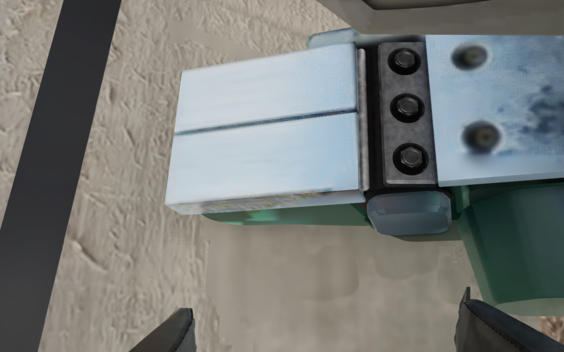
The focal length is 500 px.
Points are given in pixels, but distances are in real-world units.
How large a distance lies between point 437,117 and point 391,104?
22 millimetres

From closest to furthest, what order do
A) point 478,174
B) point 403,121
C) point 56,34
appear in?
point 478,174, point 403,121, point 56,34

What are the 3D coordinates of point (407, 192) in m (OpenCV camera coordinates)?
(0.052, 0.007, 0.207)

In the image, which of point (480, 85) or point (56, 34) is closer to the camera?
point (480, 85)

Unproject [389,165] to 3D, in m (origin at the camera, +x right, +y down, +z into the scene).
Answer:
(0.044, -0.004, 0.204)

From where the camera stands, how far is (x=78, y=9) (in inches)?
9.84

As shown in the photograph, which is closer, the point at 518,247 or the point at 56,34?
the point at 518,247

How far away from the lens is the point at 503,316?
9.3 centimetres

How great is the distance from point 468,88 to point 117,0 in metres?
0.18

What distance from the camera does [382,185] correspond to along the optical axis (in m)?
0.20

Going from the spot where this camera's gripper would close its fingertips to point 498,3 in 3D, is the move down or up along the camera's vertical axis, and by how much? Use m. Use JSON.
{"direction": "up", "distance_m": 0.038}

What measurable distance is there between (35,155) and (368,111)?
149 mm

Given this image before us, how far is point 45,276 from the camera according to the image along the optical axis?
202 millimetres

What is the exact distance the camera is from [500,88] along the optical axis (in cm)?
19.9

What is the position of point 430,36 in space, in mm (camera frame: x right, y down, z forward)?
(66, -62, 218)

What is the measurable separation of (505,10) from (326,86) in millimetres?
213

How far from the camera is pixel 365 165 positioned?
0.688ft

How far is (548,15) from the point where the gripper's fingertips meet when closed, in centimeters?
9.7

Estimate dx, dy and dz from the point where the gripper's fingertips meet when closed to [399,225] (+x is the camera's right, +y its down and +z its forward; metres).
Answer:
(0.041, -0.011, 0.109)

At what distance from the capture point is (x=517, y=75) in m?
0.20

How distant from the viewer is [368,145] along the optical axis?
215 mm

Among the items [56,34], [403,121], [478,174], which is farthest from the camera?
[56,34]

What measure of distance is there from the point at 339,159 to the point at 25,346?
0.473 feet

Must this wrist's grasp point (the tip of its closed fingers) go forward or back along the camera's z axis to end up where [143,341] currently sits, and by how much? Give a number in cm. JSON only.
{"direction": "back", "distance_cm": 2.2}

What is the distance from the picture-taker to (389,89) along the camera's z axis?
0.22 meters
